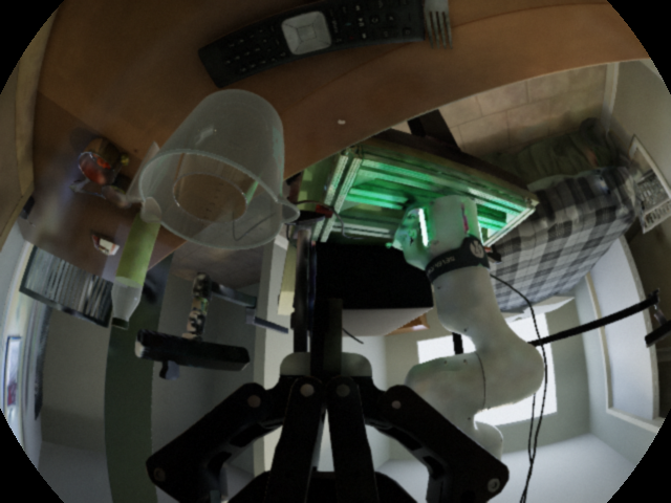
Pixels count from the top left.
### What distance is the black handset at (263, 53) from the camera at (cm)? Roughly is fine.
16cm

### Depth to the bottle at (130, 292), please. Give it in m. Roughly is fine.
0.31m

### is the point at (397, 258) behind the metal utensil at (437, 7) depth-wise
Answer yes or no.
yes

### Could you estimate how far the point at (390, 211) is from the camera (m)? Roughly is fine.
0.58m

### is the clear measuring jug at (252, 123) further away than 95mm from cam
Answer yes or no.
yes

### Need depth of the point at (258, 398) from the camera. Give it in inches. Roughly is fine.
3in

